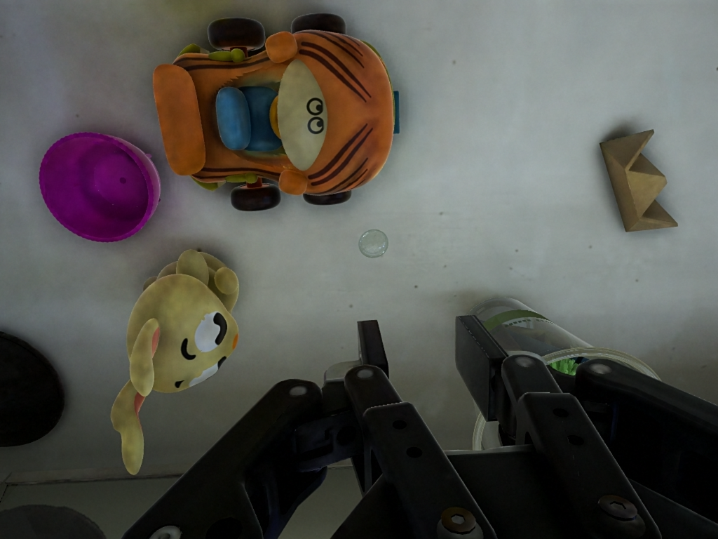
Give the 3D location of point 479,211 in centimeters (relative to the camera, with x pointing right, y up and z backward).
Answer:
(7.9, 3.8, -29.5)

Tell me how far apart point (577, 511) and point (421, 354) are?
257mm

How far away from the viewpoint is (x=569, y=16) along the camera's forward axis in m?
0.259

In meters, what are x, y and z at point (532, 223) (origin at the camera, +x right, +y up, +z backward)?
(0.115, 0.030, -0.300)

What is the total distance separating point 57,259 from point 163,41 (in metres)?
0.153

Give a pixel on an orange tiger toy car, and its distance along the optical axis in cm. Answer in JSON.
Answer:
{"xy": [334, 137], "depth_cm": 21.8}

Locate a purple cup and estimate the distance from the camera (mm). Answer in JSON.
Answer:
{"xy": [93, 195], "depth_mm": 277}

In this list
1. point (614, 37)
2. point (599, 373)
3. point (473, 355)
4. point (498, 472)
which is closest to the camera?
point (498, 472)

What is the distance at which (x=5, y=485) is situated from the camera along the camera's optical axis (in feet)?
1.101

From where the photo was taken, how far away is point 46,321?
307 millimetres

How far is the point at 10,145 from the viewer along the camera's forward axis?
0.883 feet

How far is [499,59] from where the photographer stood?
265 mm

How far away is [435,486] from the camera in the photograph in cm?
7.8

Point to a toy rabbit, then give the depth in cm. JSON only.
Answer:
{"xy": [184, 319], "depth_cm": 21.0}

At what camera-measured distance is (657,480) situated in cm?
10.9

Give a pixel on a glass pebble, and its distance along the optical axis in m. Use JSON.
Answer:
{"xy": [373, 243], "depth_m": 0.291}

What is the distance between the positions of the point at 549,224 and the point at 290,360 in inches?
7.90

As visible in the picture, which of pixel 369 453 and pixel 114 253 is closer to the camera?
pixel 369 453

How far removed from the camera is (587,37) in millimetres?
264

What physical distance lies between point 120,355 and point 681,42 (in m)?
0.409

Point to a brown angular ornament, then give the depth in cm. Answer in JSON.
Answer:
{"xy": [637, 188], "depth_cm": 27.2}

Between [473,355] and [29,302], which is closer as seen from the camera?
[473,355]
